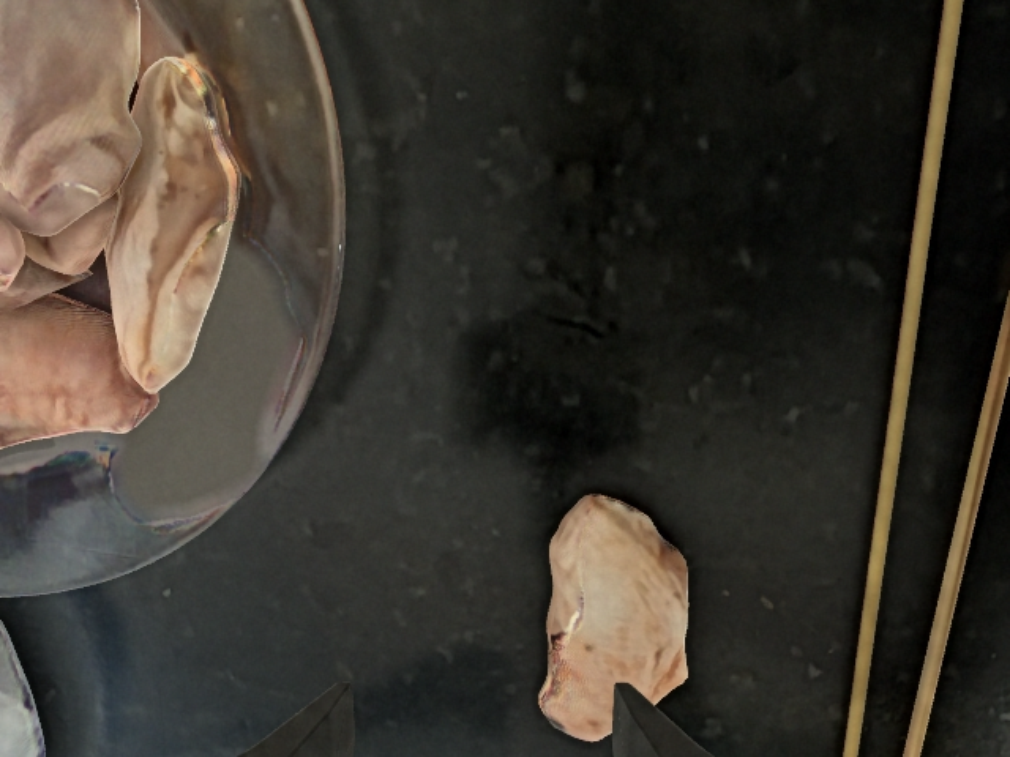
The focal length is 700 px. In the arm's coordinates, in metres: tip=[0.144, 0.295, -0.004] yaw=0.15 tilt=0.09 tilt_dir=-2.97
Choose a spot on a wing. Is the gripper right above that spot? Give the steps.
Wing: at (643, 609)
Spot straight below the gripper: (514, 523)
Gap right in the image ≈ 0.039 m
Gap up in the image ≈ -0.019 m
Image right, in the arm's axes = (cos(yaw), sin(yaw)) = (cos(0.15), sin(0.15)) = (0.989, 0.149)
Image up, in the arm's axes = (-sin(yaw), cos(yaw)) = (-0.149, 0.989)
Move = gap right * image right + gap up * image up = 0.039 * (0.989, 0.149) + (-0.019) * (-0.149, 0.989) = (0.041, -0.013) m
Goal = tip + move = (0.144, 0.295) + (0.041, -0.013) = (0.185, 0.282) m
Distance to move = sqrt(0.041^2 + (-0.013)^2) = 0.043 m
Lined up (within 0.02 m)? 0.043 >= 0.02, so no
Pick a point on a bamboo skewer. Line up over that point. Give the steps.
Bamboo skewer: at (939, 128)
Spot straight below the gripper: (514, 523)
Gap right in the image ≈ 0.107 m
Gap up in the image ≈ 0.115 m
Image right, in the arm's axes = (cos(yaw), sin(yaw)) = (cos(0.15), sin(0.15)) = (0.989, 0.149)
Image up, in the arm's axes = (-sin(yaw), cos(yaw)) = (-0.149, 0.989)
Move = gap right * image right + gap up * image up = 0.107 * (0.989, 0.149) + 0.115 * (-0.149, 0.989) = (0.089, 0.130) m
Goal = tip + move = (0.144, 0.295) + (0.089, 0.130) = (0.233, 0.425) m
Distance to move = sqrt(0.089^2 + 0.130^2) = 0.158 m
Lined up before the move (within 0.02 m)? 0.158 >= 0.02, so no
